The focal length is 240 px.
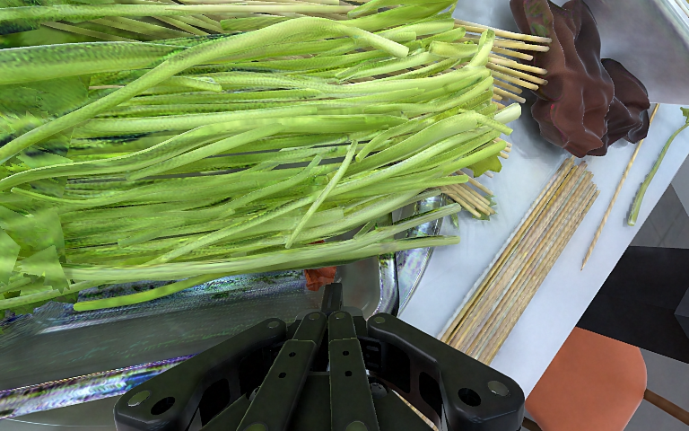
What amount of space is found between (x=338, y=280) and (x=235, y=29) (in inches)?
7.66

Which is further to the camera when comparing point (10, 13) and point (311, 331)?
point (10, 13)

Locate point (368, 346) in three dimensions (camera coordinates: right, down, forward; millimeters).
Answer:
(10, 57, 104)

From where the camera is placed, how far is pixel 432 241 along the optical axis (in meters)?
0.17

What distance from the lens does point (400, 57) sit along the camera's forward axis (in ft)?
0.49

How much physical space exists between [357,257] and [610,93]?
264 mm

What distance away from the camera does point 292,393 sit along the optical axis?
6.9 cm

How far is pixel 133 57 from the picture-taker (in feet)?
0.34

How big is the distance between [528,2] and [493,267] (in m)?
0.22

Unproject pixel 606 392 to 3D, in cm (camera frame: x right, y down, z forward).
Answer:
(73.3, 49.6, 66.5)

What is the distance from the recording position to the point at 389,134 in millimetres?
132

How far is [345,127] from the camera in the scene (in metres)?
0.12

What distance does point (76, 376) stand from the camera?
0.12m

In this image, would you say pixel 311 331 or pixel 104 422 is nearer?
pixel 311 331

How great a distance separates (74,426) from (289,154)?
0.19m

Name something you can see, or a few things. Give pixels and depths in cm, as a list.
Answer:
- bare skewer (469,351): 19.4 cm
- green stalk (139,272): 10.1 cm

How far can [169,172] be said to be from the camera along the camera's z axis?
0.11 m
